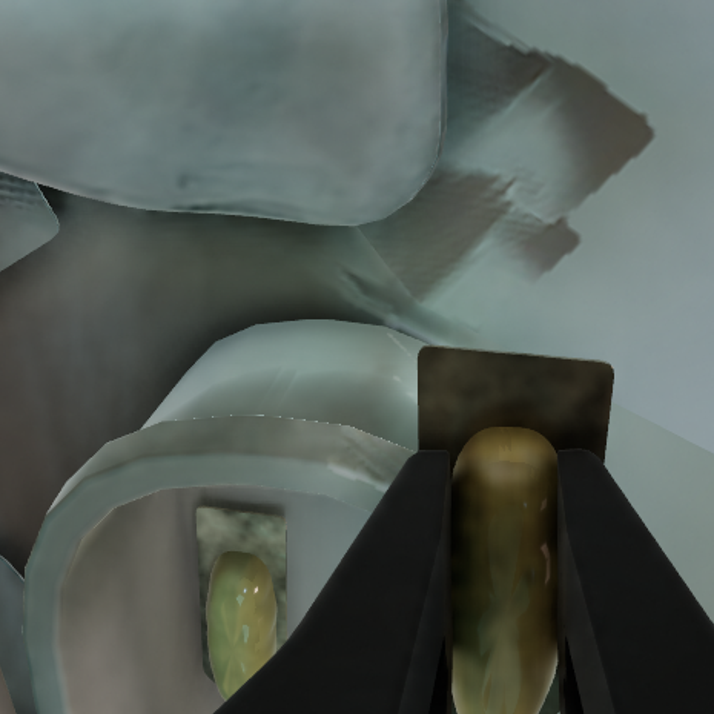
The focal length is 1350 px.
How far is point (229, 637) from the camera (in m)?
0.207
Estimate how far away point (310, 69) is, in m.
0.159
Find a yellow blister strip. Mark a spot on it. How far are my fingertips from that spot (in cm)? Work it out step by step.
Where the fingertips would meet: pixel (503, 506), depth ≈ 11.5 cm
Yellow blister strip: pixel (241, 641), depth ≈ 20.7 cm
Ahead = object depth - fingertip depth = 20.7 - 11.5 = 9.2 cm
Right of the fingertips ≈ -3.9 cm
Down from the fingertips ≈ 4.4 cm
Distance = sqrt(ahead^2 + right^2 + down^2) = sqrt(9.2^2 + (-3.9)^2 + 4.4^2) = 10.9 cm
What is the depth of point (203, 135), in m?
0.164
